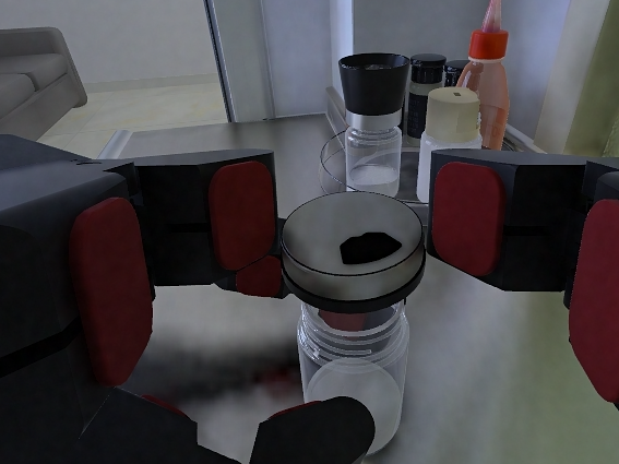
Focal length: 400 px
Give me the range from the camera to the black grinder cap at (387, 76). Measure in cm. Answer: That's 31.4 centimeters.
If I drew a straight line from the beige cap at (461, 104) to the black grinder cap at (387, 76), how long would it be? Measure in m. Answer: Estimated: 0.063 meters.
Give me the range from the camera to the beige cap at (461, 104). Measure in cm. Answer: Looks like 31.0 centimeters.
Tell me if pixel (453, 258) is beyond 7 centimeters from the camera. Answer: yep
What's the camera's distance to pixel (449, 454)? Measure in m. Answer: It's about 0.207 meters away.
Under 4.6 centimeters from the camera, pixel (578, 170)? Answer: nope
